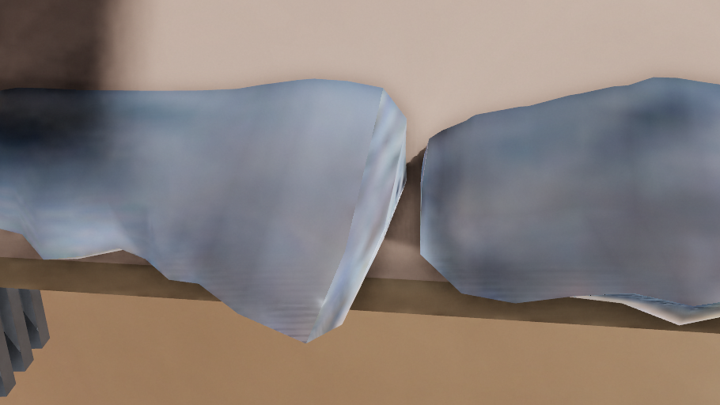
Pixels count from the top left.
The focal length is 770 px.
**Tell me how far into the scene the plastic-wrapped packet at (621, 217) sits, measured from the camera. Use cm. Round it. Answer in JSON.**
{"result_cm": 3}

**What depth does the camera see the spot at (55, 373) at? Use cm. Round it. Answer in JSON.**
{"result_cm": 31}

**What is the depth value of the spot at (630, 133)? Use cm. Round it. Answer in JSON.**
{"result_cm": 3}

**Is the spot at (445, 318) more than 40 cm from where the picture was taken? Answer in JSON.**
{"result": false}

